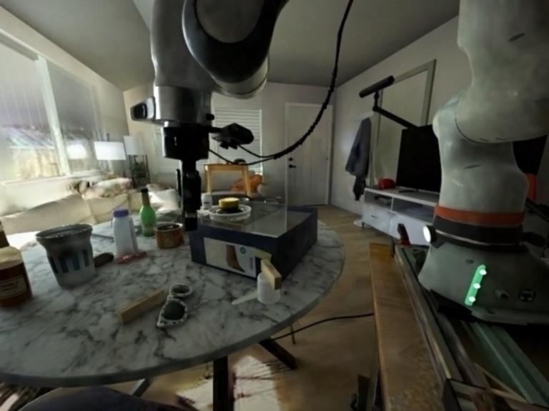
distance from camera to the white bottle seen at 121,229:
0.59 metres
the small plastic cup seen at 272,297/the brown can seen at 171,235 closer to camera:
The small plastic cup
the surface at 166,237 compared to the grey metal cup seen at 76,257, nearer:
The grey metal cup seen at 76,257
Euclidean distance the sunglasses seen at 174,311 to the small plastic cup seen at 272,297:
0.18 metres
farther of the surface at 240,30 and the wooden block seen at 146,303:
The wooden block seen at 146,303
